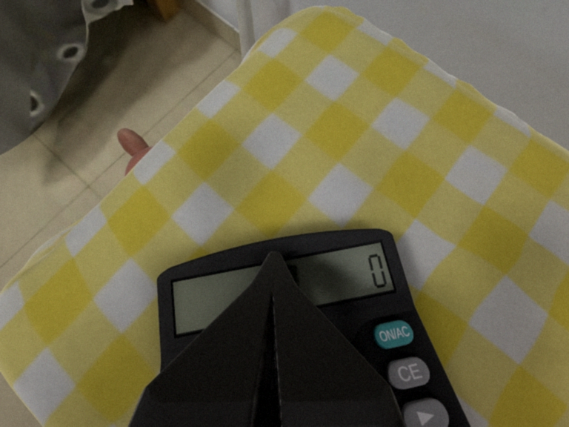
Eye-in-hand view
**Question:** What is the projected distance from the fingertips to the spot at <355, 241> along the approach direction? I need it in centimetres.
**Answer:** 1.0 centimetres

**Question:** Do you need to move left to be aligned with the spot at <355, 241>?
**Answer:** no

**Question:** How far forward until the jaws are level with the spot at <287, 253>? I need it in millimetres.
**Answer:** 6 millimetres

